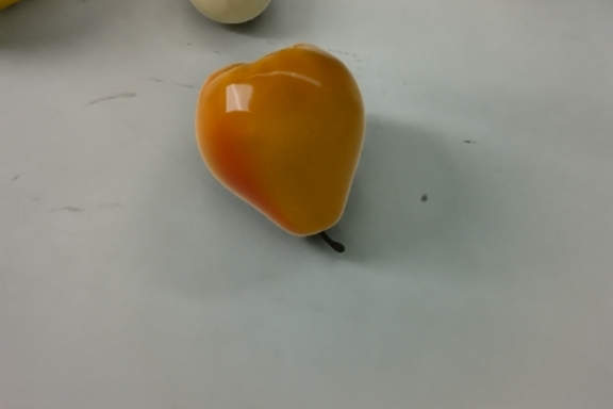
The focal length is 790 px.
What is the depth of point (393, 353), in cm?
38.1
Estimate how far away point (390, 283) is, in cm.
39.7
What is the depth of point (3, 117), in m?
0.408
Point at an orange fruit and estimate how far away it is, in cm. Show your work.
Position in the image: (287, 154)
Opposite edges: (264, 215), (294, 44)
Size in pixels = √((294 - 264)² + (215 - 44)²) = 174 px
True size ≈ 8.1 cm
Depth = focal length × true size / size in pixels = 790 × 8.1 / 174 = 36.8 cm
